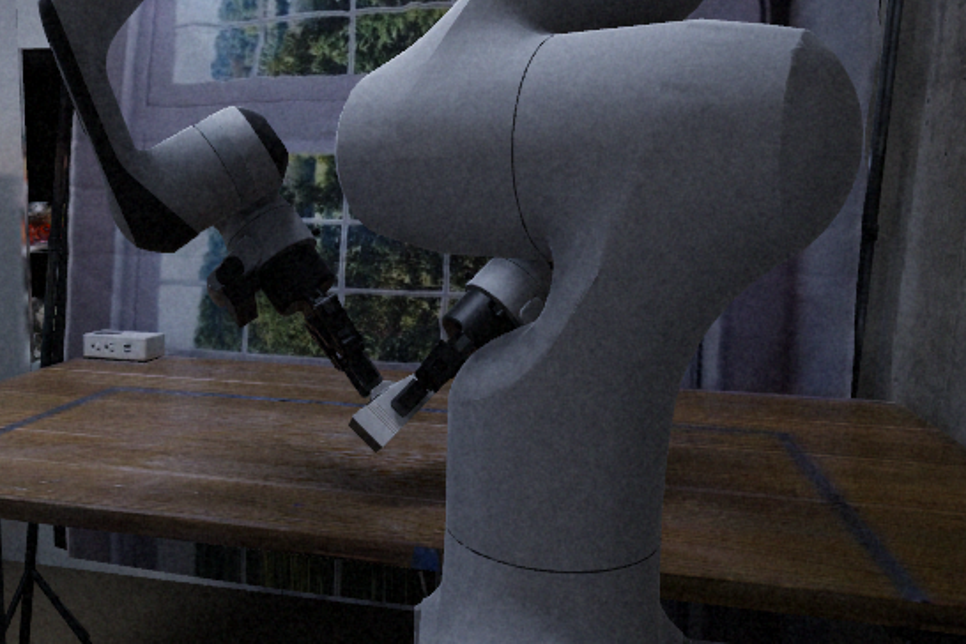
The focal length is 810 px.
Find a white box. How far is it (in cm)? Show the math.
Position in the image: (151, 351)
Edges: (83, 343), (164, 348)
Span in the image = sqrt((164 - 83)^2 + (348 - 343)^2) = 81 px
Physical span ≈ 15.3 cm
Distance from the camera = focal length * physical span / span in the image = 810 * 15.3 / 81 = 153.0 cm
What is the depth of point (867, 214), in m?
1.319
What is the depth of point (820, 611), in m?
0.675
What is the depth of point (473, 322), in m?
0.877
